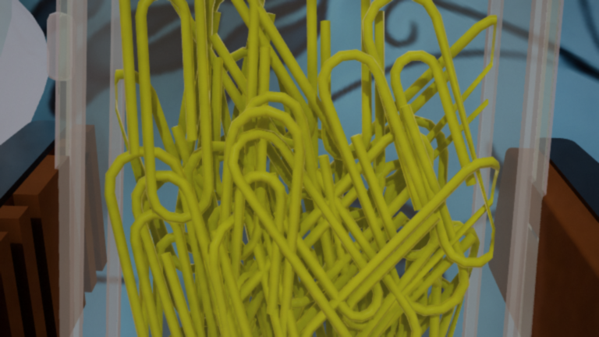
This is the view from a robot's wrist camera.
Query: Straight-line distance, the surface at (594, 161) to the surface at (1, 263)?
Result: 53mm
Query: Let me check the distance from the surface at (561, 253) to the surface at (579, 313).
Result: 6mm
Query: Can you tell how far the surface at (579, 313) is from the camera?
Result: 51mm
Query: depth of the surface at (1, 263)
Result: 48mm
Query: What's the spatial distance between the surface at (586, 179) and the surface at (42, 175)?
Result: 48mm
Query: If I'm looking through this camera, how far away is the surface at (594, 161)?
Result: 66mm
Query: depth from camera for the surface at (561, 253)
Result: 55mm
